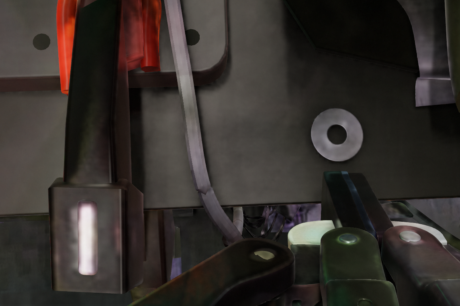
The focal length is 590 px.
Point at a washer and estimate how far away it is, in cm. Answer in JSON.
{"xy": [331, 120], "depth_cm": 20.8}
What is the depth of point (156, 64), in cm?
19.4
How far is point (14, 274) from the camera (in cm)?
101.9
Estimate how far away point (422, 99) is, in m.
0.209
